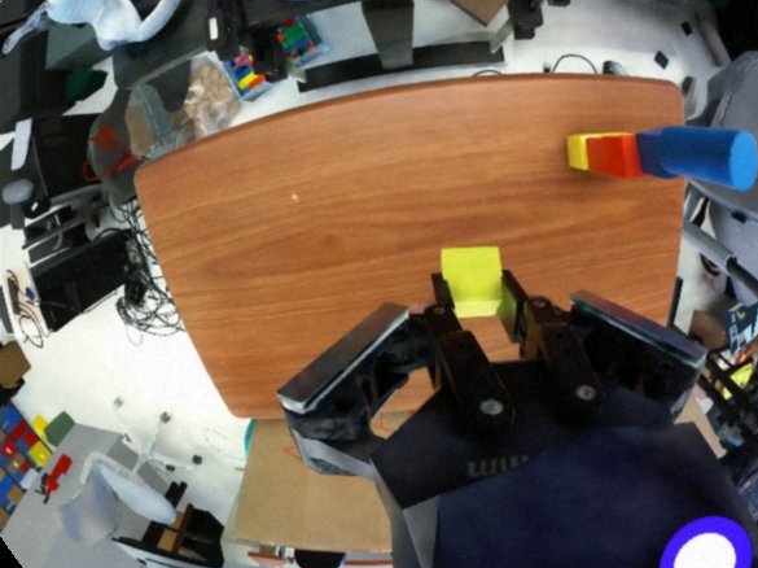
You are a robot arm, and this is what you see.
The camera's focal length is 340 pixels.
Are my finger tips less than 0.41 metres off from the yellow rectangular block at [573, 151]? (yes/no) yes
to point at the red arch block at [621, 152] how must the gripper move in left right and up down
[m] right 0.11 metres / up 0.08 metres
How far forward is the red arch block at [621, 152], measured from the fingertips along where the gripper points? [m] 0.05 metres
